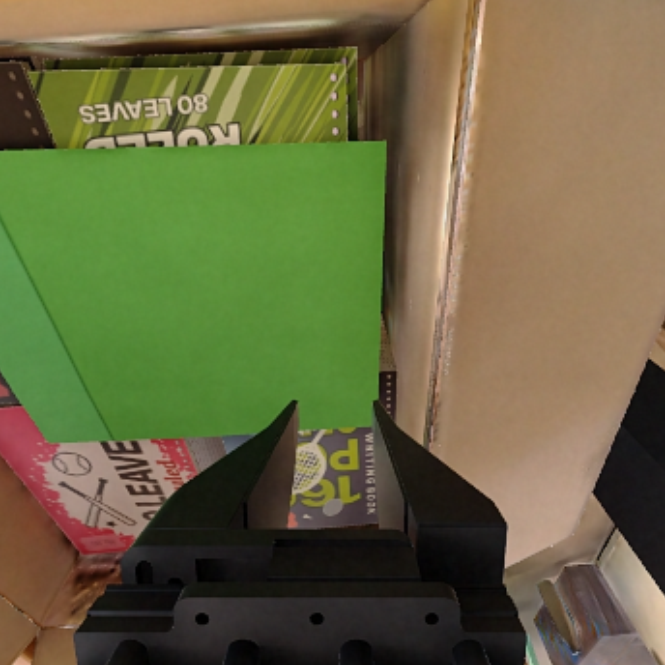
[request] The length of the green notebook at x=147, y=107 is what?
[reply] Along its longest axis, the green notebook at x=147, y=107 measures 0.145 metres.
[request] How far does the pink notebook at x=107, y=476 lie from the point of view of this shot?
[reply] Relative to the camera, the pink notebook at x=107, y=476 sits at a depth of 0.315 metres.
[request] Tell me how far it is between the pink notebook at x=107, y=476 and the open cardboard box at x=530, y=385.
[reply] Between the pink notebook at x=107, y=476 and the open cardboard box at x=530, y=385, the distance is 0.343 metres.
